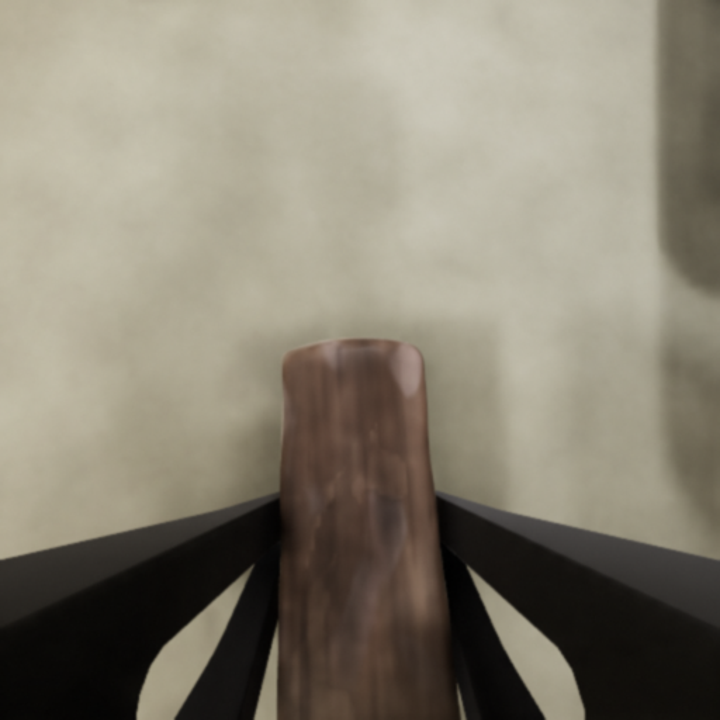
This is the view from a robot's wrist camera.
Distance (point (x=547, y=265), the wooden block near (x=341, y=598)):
12 centimeters.
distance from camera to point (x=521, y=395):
11 centimeters.
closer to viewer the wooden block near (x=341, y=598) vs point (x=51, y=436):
The wooden block near (x=341, y=598).
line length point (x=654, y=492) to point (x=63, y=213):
21 centimeters.
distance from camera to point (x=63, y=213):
11 centimeters.
